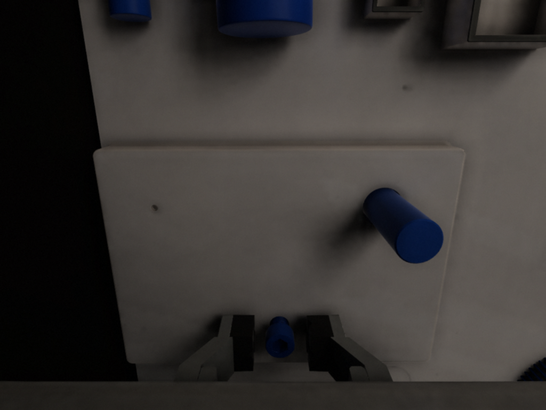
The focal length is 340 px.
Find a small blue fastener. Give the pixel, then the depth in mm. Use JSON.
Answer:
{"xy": [276, 347], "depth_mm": 149}

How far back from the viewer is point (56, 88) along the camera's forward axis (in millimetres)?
145

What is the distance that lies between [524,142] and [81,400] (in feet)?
0.632

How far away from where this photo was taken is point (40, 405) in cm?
9.6

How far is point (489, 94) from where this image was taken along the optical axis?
0.465 ft

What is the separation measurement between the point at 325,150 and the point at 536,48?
95 mm

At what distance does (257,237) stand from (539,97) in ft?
0.438

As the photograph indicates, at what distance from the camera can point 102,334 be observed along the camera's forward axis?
185mm

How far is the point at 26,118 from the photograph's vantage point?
0.149 meters

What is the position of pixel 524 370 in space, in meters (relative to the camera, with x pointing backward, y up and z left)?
(-0.187, -0.092, -0.139)

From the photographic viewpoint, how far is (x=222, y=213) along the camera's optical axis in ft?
0.467

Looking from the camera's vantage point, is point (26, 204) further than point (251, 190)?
Yes

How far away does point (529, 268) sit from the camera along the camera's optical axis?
167 mm

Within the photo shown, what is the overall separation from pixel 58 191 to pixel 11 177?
0.022 m

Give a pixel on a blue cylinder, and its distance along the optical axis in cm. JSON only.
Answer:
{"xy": [425, 241], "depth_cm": 10.8}

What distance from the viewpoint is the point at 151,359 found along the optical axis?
0.165m

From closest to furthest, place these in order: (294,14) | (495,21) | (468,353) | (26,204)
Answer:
(294,14)
(495,21)
(26,204)
(468,353)

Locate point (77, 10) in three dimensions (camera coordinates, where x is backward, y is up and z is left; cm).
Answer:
(-13.6, 7.9, 7.9)
